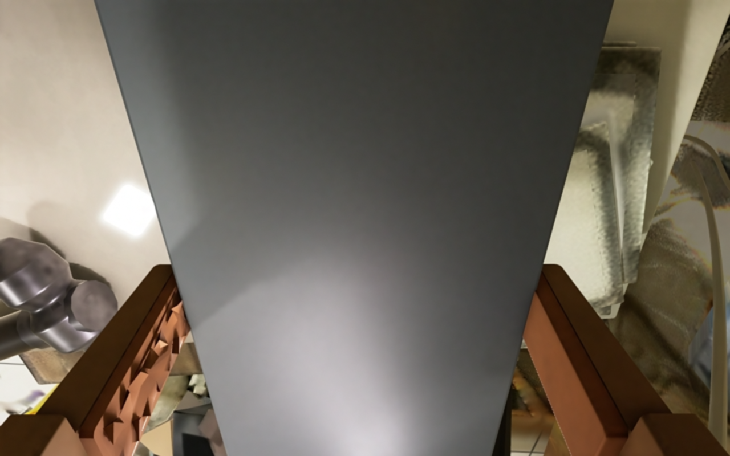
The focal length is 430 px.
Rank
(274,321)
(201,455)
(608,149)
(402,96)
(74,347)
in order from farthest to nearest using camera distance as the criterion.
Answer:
(201,455) > (74,347) > (608,149) > (274,321) > (402,96)

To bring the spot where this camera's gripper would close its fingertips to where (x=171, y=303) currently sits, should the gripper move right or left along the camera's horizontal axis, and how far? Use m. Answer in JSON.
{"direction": "left", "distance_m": 0.034}

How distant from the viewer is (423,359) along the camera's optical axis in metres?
0.090

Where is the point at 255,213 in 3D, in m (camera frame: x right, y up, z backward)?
(-0.018, 0.002, -0.072)

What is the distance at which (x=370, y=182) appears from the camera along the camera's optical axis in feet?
0.225

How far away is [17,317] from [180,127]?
0.652ft

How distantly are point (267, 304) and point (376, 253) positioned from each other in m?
0.024

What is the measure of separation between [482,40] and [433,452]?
3.76 inches

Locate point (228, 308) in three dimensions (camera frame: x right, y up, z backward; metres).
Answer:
(-0.026, -0.015, -0.083)

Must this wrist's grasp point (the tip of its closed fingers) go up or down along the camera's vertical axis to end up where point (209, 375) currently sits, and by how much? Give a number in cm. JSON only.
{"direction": "down", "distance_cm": 1.8}

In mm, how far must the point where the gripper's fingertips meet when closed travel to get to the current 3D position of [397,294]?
11

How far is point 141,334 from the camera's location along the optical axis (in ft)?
0.232

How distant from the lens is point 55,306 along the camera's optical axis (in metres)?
0.190

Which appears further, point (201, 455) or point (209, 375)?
point (201, 455)

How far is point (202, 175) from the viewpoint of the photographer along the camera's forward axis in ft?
0.224

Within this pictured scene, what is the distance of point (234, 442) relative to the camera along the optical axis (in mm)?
106

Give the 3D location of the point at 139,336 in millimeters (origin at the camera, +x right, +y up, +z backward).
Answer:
(-37, -18, -70)

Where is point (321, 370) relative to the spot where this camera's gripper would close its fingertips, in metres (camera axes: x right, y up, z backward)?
(-0.008, -0.017, -0.003)

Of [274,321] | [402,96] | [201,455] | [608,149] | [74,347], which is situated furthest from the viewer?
[201,455]

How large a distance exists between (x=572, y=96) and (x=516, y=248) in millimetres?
26

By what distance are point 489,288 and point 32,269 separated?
0.192 m

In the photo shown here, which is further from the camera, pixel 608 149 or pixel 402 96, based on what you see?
pixel 608 149

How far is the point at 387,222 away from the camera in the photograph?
0.073 m

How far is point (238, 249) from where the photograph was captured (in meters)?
0.076

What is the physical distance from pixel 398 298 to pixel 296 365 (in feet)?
0.091

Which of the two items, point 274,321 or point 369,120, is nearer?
point 369,120

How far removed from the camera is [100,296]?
8.03 inches
